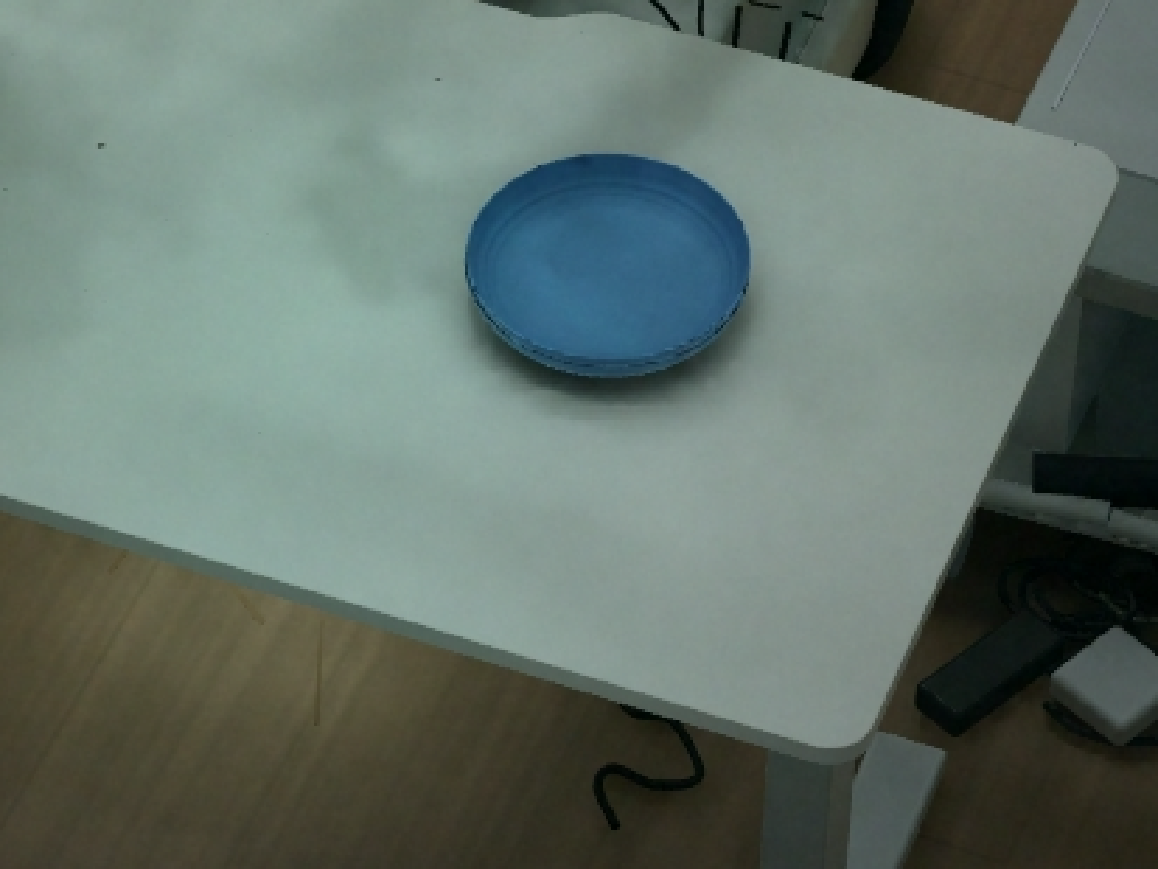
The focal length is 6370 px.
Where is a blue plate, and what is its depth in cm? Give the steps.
Location: (663, 284)
Endpoints: (466, 260), (751, 260)
Span in pixels = 751 - 466 = 285 px
Actual span ≈ 20.0 cm
Depth = focal length · actual span / span in pixels = 6370 · 20.0 / 285 = 447.0 cm
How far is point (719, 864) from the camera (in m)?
5.092
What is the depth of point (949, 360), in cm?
444.6
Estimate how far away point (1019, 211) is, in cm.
454.2
